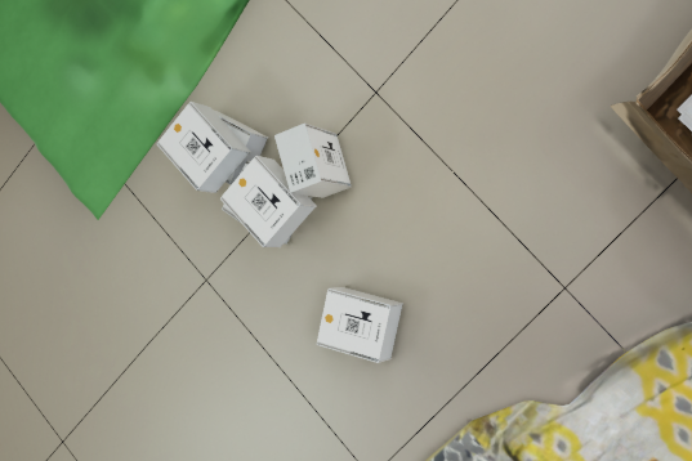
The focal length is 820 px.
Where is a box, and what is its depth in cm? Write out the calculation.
Pixel: (352, 314)
Endpoints: (322, 315), (395, 333)
Apparent size = √((395 − 322)² + (333 − 315)²) = 75 px
Physical size ≈ 16.0 cm
Distance from the camera = focal length × physical size ÷ apparent size = 820 × 16.0 ÷ 75 = 174.9 cm
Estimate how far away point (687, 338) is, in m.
1.56
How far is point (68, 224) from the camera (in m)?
2.05
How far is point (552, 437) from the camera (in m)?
1.65
